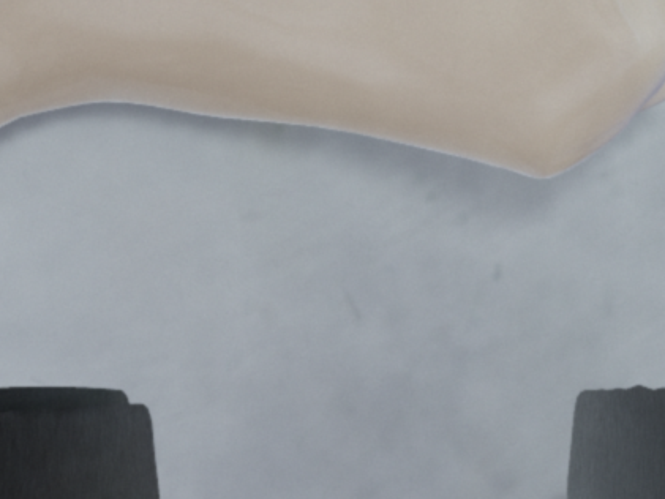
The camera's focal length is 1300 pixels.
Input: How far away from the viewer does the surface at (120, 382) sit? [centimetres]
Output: 28 cm.
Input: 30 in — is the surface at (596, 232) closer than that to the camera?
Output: Yep.
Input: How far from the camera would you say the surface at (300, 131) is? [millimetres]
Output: 301 mm.
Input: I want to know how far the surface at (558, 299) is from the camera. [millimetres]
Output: 308 mm.
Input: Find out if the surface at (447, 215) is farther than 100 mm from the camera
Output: Yep.
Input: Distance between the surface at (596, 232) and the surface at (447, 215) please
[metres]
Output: 0.04 m.
